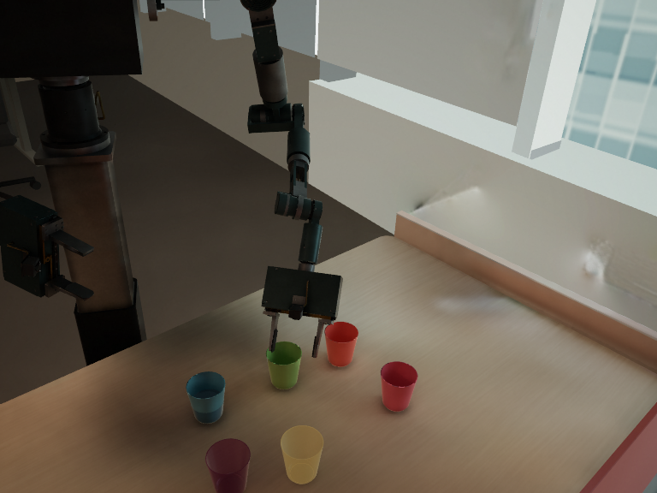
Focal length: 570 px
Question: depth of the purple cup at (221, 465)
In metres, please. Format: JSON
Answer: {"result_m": 1.04}

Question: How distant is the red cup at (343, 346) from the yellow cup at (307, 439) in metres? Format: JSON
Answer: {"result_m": 0.25}

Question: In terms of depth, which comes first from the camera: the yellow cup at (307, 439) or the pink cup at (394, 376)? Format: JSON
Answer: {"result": "yellow cup"}

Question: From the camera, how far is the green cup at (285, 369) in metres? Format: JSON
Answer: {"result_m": 1.20}

